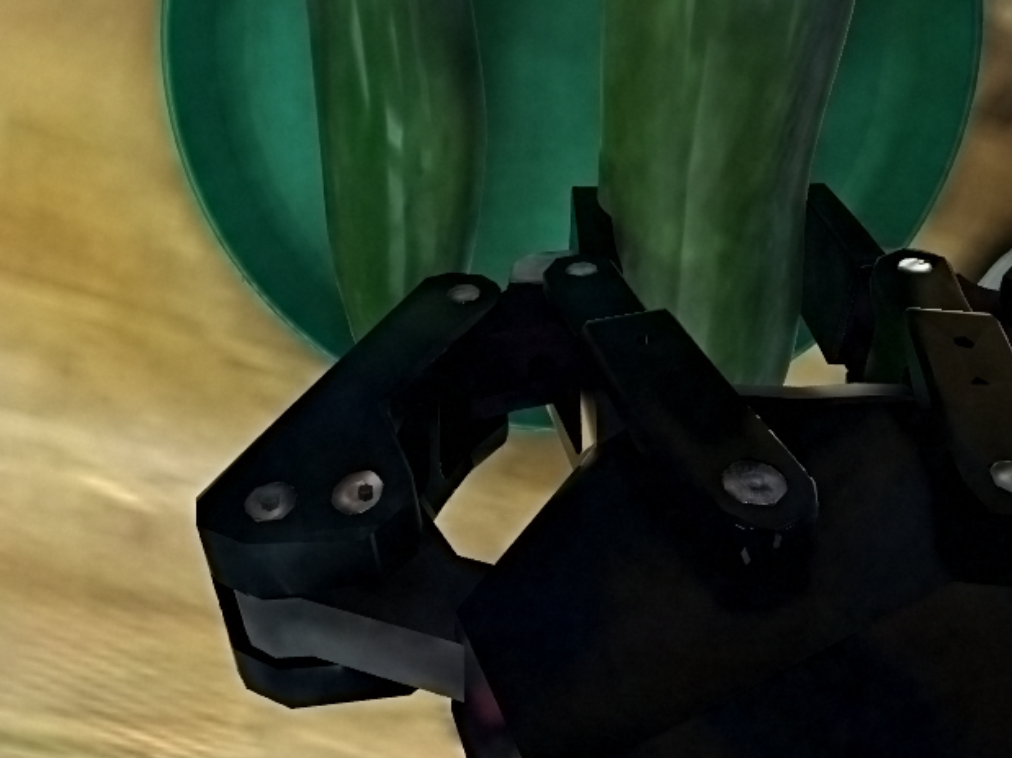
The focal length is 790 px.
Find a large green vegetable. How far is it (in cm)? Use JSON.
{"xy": [718, 214], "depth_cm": 13.7}
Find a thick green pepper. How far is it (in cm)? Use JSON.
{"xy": [412, 169], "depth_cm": 17.0}
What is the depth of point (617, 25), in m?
0.131
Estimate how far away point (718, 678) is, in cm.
6.5
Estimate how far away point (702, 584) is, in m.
0.073
